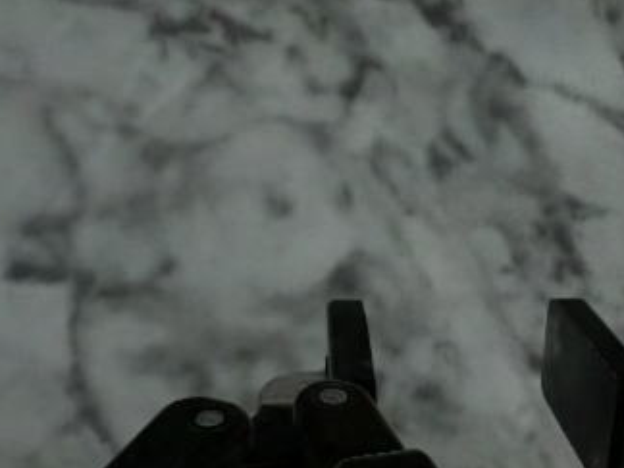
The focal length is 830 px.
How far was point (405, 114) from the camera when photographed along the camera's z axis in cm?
26.2

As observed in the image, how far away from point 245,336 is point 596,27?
15.7 cm

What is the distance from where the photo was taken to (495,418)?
26.4 centimetres

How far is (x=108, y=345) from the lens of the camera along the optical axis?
230 millimetres

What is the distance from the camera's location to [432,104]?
26.5cm

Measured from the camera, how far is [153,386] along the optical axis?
23.2 centimetres

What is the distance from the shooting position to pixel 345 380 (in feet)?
0.44

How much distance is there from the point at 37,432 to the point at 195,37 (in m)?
0.12

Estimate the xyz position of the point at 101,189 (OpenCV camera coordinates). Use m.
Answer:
(-0.059, -0.012, 0.232)

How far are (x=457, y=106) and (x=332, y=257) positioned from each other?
0.06m

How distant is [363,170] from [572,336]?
0.11 metres

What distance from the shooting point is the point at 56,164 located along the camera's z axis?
0.23 m

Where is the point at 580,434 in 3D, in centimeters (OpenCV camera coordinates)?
(4.8, 3.6, 14.9)

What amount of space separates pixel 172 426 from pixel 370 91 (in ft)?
0.54

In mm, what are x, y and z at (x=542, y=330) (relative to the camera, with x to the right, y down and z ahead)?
(74, 31, 271)

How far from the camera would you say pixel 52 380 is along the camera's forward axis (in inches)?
8.84

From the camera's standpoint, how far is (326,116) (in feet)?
0.83
